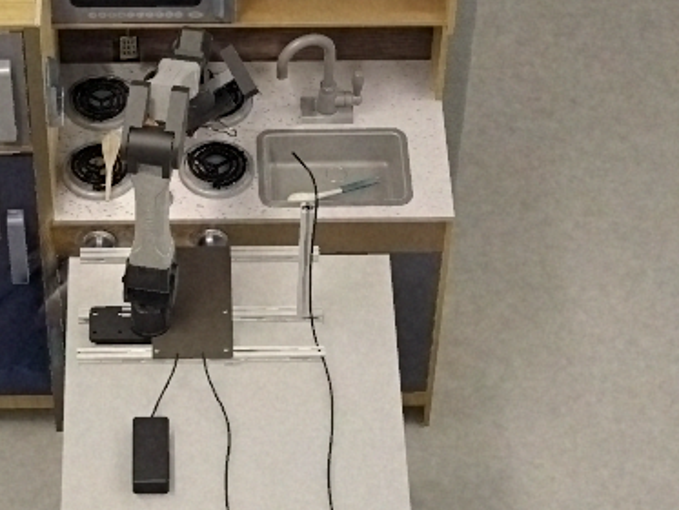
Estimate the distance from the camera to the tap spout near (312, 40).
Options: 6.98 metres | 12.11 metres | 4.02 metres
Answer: 4.02 metres
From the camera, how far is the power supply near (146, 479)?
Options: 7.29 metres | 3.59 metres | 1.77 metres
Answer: 3.59 metres
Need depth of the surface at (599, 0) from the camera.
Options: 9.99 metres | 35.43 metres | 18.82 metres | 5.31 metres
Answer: 5.31 metres
